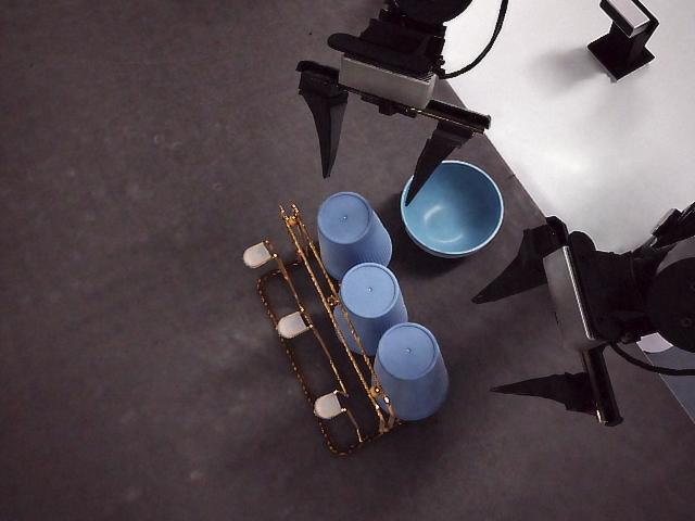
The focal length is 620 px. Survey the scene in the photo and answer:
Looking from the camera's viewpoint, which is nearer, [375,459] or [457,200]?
[375,459]

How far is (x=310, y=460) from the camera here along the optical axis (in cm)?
69.0

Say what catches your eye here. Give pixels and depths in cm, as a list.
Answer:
- blue cup [408,345]: 58.2 cm
- gold wire cup rack [329,403]: 56.8 cm

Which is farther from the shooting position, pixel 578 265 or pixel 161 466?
pixel 161 466

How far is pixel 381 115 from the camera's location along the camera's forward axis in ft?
2.73

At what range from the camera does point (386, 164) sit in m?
0.81

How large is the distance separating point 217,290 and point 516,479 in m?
0.41

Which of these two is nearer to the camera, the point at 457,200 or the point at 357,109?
the point at 457,200

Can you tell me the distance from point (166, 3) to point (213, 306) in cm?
46.6

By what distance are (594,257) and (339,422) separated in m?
0.37

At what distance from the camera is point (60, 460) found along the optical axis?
0.69 meters

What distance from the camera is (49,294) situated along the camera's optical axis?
0.76 metres

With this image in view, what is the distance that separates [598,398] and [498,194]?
315mm

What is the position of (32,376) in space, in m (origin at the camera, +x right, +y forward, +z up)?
(-0.369, 0.726, -0.135)

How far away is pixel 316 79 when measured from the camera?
53.1 cm

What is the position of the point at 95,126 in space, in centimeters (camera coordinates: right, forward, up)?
(-34.0, 83.7, 18.1)

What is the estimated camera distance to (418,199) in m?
0.77

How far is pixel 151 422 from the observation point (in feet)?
2.32
